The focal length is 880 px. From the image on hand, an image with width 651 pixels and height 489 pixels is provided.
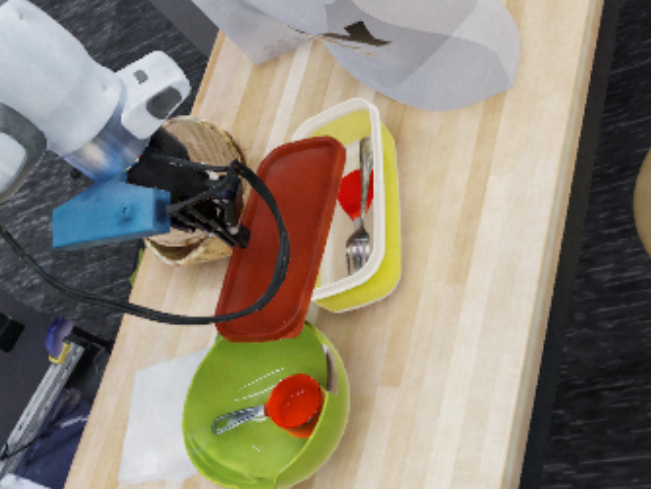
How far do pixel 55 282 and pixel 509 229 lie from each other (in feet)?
1.464

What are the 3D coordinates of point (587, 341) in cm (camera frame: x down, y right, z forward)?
(20.8, 56.0, 186.0)

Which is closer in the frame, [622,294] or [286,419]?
[286,419]

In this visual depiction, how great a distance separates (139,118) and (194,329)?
38.4 centimetres

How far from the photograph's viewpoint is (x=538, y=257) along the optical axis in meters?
0.864

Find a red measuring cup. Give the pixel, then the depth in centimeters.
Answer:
[292,398], 93.1 centimeters

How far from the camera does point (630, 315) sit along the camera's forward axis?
1.833 metres

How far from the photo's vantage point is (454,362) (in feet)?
2.819

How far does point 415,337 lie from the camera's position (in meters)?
0.901

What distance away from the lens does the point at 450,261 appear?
923 millimetres

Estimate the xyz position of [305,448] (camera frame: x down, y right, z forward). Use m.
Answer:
(0.191, -0.018, 0.803)

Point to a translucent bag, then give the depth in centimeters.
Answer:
(464, 59), 94.1 centimeters

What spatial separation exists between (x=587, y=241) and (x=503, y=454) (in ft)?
4.219

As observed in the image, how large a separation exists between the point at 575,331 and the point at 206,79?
3.278 ft

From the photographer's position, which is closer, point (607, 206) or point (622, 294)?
point (622, 294)

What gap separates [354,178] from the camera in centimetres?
105.2

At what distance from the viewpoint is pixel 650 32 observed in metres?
2.164

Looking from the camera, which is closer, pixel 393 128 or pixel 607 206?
pixel 393 128

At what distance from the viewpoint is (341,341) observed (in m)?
0.955
